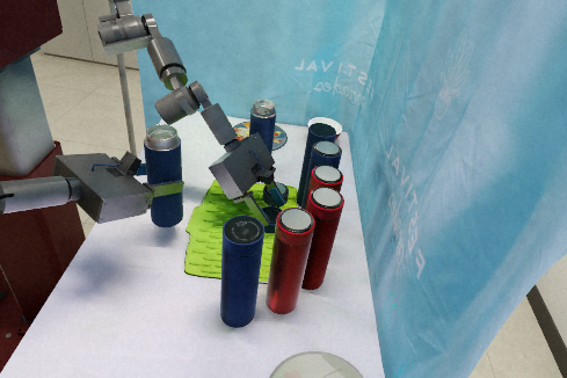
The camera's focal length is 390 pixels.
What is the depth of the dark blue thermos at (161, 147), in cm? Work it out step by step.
Real size ≈ 10.6 cm
Edges: (160, 124), (165, 182)
Size in the image = √((165 − 160)² + (182 − 124)²) = 58 px
Distance from the camera = focal length × real size / size in the image = 390 × 10.6 / 58 = 71.3 cm
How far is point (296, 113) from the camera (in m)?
1.277
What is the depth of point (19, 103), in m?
0.713
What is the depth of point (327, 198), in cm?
67.6
